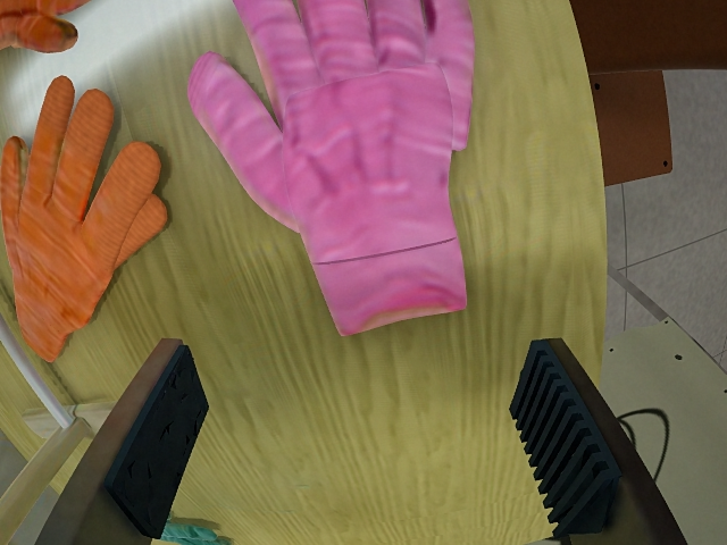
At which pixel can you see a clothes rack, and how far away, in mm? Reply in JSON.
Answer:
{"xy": [60, 421], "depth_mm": 203}

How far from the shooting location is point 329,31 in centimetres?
11.6

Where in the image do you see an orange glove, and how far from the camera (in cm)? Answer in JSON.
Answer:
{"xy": [73, 248], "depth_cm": 15.3}

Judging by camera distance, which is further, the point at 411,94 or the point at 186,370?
the point at 411,94

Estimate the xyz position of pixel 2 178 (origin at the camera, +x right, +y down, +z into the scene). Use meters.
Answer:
(-0.207, -0.054, 0.140)

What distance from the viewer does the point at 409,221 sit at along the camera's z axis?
5.44 inches

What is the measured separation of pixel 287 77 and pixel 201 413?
0.115 meters

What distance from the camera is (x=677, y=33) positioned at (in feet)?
0.482

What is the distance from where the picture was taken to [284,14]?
0.113 metres

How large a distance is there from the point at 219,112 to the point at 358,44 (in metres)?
0.058

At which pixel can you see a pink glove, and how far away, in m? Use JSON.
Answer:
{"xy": [365, 226], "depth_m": 0.139}

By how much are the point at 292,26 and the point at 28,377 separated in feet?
0.922

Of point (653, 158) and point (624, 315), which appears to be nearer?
point (653, 158)

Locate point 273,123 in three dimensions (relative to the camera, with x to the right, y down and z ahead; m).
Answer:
(-0.035, -0.057, 0.134)

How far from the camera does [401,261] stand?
0.476ft

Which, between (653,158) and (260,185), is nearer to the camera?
(260,185)

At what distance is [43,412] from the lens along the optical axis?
22.6 cm

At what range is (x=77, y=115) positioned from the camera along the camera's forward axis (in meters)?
0.128

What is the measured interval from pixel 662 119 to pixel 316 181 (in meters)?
0.754

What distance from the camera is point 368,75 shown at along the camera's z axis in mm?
121
